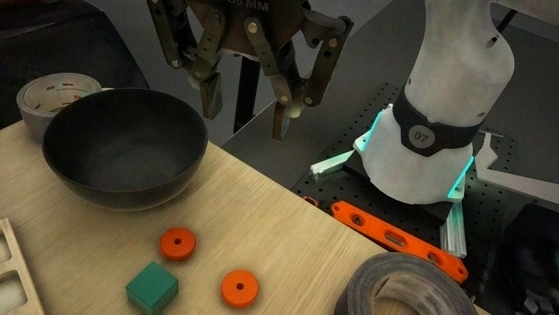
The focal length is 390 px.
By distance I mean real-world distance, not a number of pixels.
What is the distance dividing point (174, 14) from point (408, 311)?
35.9 cm

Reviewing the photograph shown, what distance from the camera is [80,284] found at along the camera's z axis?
1.224ft

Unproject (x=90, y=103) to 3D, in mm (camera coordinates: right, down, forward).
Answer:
(-227, -64, 472)

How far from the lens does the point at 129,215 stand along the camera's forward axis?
436 mm

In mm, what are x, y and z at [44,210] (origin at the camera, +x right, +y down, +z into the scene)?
(-252, 57, 422)

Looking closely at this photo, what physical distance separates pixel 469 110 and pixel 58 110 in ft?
1.757

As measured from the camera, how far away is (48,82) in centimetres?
50.7

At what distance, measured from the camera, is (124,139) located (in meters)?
0.507

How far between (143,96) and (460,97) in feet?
1.276

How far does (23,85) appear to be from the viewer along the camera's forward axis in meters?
0.701

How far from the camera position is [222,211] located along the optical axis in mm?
462

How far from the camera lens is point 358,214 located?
570 millimetres

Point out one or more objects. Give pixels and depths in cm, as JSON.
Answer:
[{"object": "green block", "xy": [153, 288], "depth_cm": 35.6}, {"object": "orange ring", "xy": [244, 299], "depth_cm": 37.8}, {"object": "black bowl", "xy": [137, 134], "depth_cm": 51.3}]

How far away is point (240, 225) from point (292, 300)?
0.104 metres

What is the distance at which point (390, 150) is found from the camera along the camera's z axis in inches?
22.27

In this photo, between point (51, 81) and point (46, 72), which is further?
point (46, 72)

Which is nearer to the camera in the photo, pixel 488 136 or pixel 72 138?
pixel 72 138

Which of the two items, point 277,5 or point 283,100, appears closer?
point 277,5
